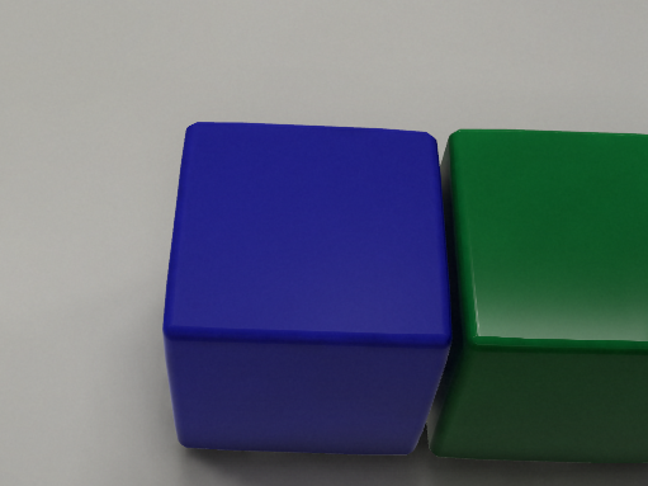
What's the depth of the blue cube located at (341, 307) in this frame? Answer in a sentence.

From the lens, the blue cube located at (341, 307) is about 17 cm away.

the depth at the spot at (209, 45)? Answer in a sentence.

The camera sees the spot at (209, 45) at a depth of 27 cm.

What distance is there between the spot at (415, 437) and the blue cube located at (341, 307)? Answer in a sentence.

The straight-line distance between the spot at (415, 437) and the blue cube located at (341, 307) is 4 cm.

What's the camera depth reading for the spot at (303, 394)? Answer in a sentence.

From where the picture was taken, the spot at (303, 394) is about 19 cm away.

